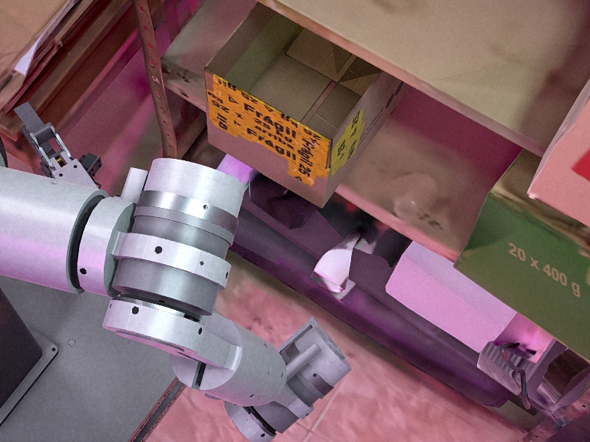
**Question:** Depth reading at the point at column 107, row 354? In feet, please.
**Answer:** about 6.8 ft

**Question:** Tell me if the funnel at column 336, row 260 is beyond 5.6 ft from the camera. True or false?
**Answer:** true

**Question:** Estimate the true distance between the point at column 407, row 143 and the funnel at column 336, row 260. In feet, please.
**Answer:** about 1.3 ft

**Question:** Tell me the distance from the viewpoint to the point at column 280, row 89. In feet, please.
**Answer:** about 6.2 ft

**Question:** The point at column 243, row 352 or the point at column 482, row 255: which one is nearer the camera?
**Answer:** the point at column 243, row 352

